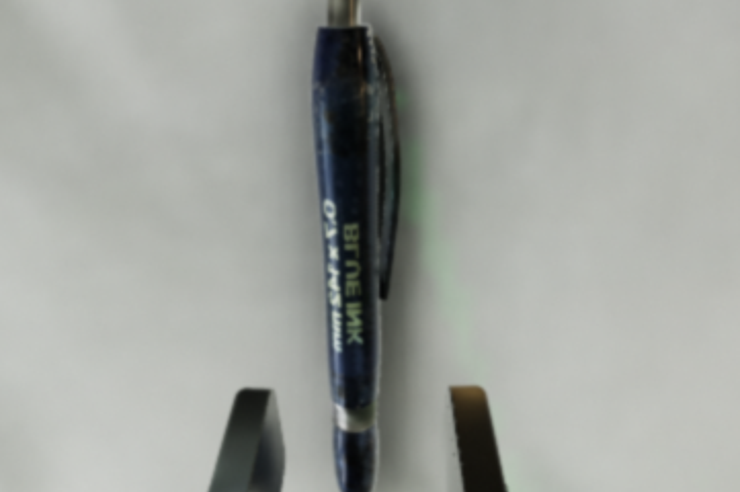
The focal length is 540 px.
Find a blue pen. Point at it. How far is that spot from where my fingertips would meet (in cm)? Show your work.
Where the fingertips would meet: at (360, 421), depth ≈ 9.9 cm
Blue pen: at (355, 353), depth ≈ 10.6 cm
Forward = object depth - fingertip depth = 10.6 - 9.9 = 0.7 cm
Right of the fingertips ≈ -0.1 cm
Down from the fingertips ≈ -1.2 cm
Straight-line distance = √(forward² + right² + down²) = √(0.7² + (-0.1)² + (-1.2)²) = 1.4 cm
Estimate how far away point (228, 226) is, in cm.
10.3
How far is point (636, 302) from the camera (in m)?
0.114
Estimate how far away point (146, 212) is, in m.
0.101
